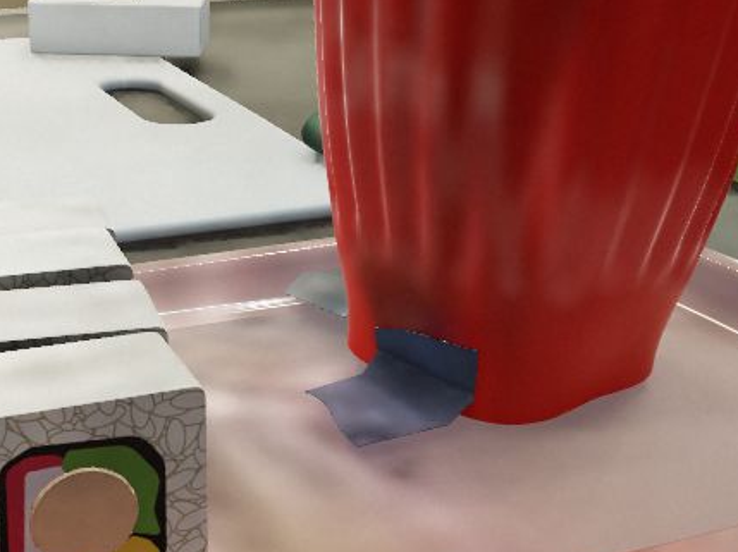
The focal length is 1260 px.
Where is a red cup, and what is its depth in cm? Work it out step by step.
Pixel: (585, 195)
Edge pixels: (322, 142), (734, 175)
Size in pixels = √((734 − 322)² + (175 − 142)²) = 413 px
Real size ≈ 7.4 cm
Depth = focal length × real size / size in pixels = 1260 × 7.4 / 413 = 22.6 cm
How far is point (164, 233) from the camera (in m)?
0.347
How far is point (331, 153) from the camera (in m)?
0.242
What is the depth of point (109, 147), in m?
0.415
